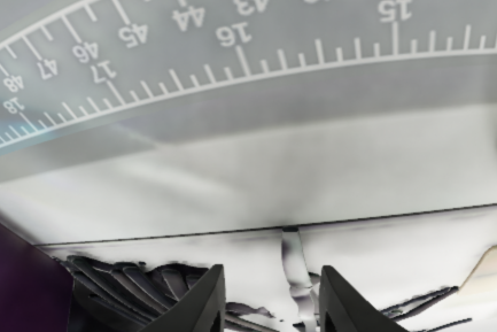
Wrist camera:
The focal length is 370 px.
axial distance tip to the fabric strip @ (290,265): 0.3 inches
fingertip distance (pixel (250,295)): 2.1 inches
pixel (483,313) distance along gripper axis: 2.3 inches
end effector advance needed to reach pixel (448,284): 1.0 inches
finger alignment to pixel (448,284): 3.3 inches to the right, then 1.2 inches down
TCP correction for pixel (483,313): 5.7 inches to the right, then 3.5 inches down
